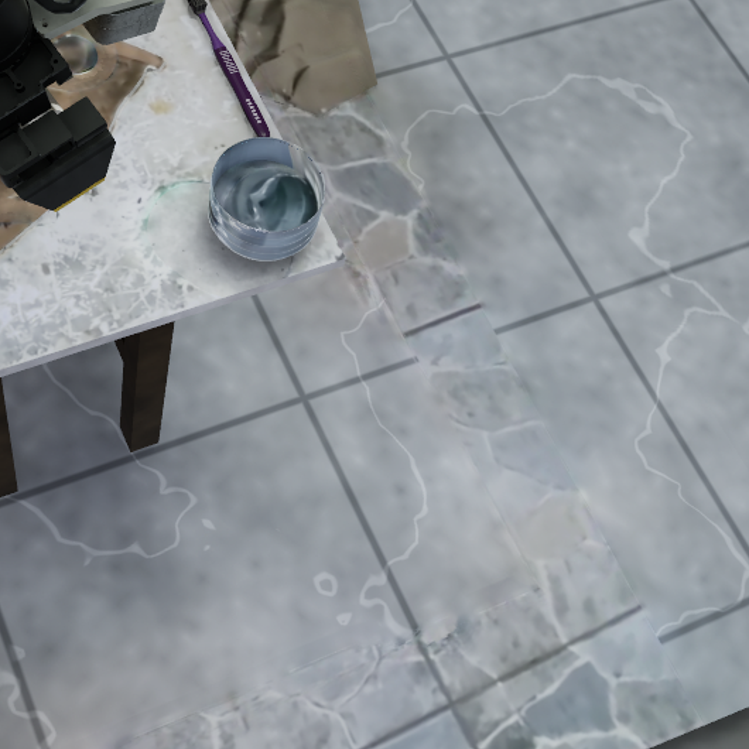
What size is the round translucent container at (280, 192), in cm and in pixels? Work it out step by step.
True span ≈ 9.8 cm
Edges: (250, 258), (279, 140)
Span in pixels = √((279 − 250)² + (258 − 140)²) = 122 px
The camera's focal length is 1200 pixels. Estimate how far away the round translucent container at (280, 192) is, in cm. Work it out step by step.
Depth = focal length × true span ÷ span in pixels = 1200 × 9.8 ÷ 122 = 96.4 cm
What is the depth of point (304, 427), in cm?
142.9
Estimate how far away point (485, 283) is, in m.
1.550
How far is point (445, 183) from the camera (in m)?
1.613
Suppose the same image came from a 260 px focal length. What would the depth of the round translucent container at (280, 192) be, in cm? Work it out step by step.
Depth = focal length × true span ÷ span in pixels = 260 × 9.8 ÷ 122 = 20.9 cm
